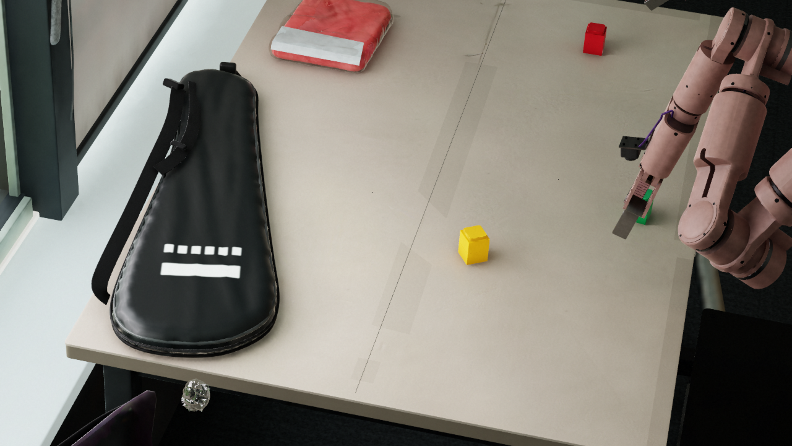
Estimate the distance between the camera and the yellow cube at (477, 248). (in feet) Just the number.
8.0
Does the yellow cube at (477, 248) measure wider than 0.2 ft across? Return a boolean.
False
